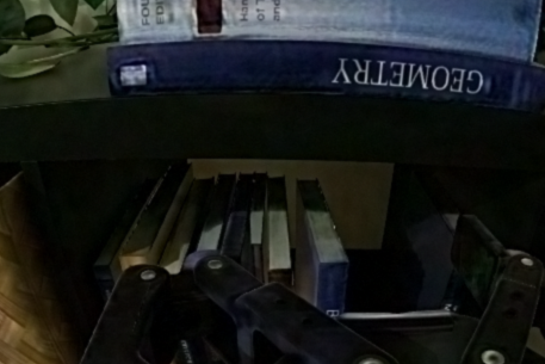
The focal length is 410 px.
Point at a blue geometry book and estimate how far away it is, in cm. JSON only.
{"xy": [372, 72], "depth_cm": 20.6}
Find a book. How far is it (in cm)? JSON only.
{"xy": [279, 208], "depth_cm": 39.0}
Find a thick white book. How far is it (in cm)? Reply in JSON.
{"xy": [472, 12], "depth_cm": 18.9}
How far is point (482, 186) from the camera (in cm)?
34.1
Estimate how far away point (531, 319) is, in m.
0.083
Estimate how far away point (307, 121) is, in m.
0.218
